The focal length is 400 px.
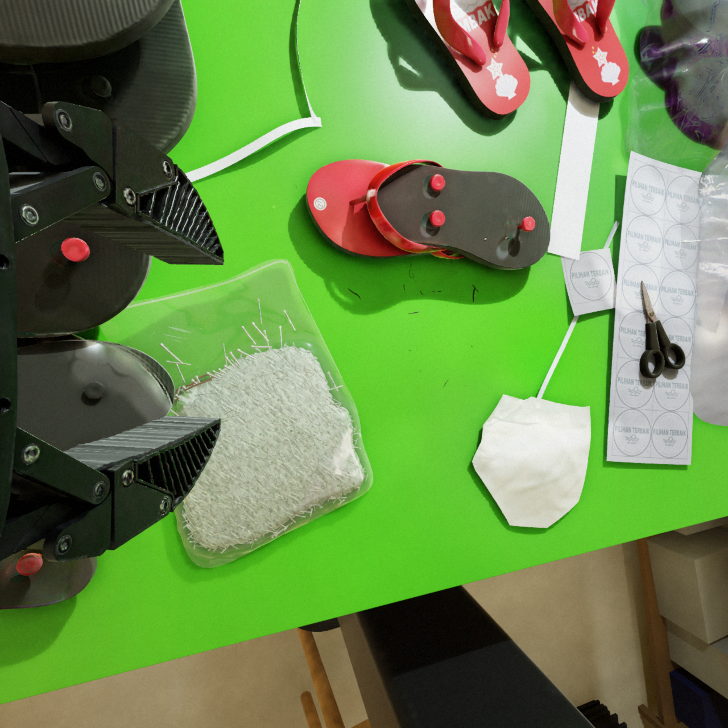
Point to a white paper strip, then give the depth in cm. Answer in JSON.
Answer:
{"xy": [571, 151], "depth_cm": 38.5}

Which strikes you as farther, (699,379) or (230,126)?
(699,379)

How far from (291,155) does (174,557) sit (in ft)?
1.046

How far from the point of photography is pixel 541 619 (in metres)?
1.358

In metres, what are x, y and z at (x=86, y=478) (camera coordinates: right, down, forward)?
(-0.073, 0.030, 0.106)

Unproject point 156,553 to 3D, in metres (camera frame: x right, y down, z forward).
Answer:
(-0.150, 0.137, 0.289)

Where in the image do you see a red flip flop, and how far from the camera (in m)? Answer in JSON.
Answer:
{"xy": [452, 21], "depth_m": 0.320}

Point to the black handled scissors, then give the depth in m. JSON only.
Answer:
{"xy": [657, 336], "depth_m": 0.394}

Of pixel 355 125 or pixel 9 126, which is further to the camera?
pixel 355 125

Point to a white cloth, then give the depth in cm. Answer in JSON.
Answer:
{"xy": [525, 475], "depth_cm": 35.0}

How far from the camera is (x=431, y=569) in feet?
1.124

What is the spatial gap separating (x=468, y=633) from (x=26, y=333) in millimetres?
487

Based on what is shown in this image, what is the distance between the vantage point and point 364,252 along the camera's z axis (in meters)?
0.316

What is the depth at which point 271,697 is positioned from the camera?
1.133m

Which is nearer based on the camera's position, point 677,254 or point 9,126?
point 9,126

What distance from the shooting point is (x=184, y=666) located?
3.538 ft

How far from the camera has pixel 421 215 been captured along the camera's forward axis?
31.2cm

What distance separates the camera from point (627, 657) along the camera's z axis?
144.5 centimetres

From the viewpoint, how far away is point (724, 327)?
408 millimetres

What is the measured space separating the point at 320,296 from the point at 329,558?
0.690 feet

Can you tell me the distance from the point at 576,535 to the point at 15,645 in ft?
1.474
